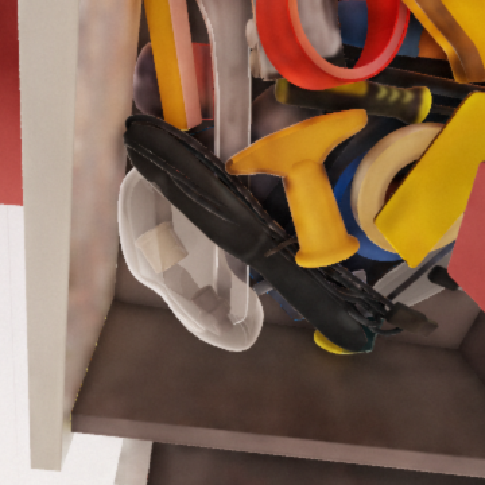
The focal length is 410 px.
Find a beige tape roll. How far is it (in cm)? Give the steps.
Position in the image: (379, 169)
Edge pixels: (367, 235), (408, 125)
Apparent span = √((408 - 367)² + (235 - 125)²) = 117 px
Real span ≈ 6.1 cm
Distance from the camera = focal length × real span / apparent span = 410 × 6.1 / 117 = 21.4 cm
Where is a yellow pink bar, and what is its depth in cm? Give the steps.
Position in the image: (179, 53)
Edge pixels: (155, 66), (193, 61)
Apparent span = √((193 - 155)² + (66 - 61)²) = 38 px
Real span ≈ 2.1 cm
Distance from the camera = focal length × real span / apparent span = 410 × 2.1 / 38 = 22.7 cm
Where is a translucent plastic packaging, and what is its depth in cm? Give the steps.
Position in the image: (170, 255)
Edge pixels: (118, 203), (255, 340)
Apparent span = √((255 - 118)² + (340 - 203)²) = 194 px
Real span ≈ 12.2 cm
Distance from the camera = focal length × real span / apparent span = 410 × 12.2 / 194 = 25.8 cm
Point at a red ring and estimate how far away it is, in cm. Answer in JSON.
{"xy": [280, 51], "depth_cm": 18.8}
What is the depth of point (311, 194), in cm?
21.6
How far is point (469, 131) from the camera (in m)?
0.20
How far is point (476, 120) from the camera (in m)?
0.20
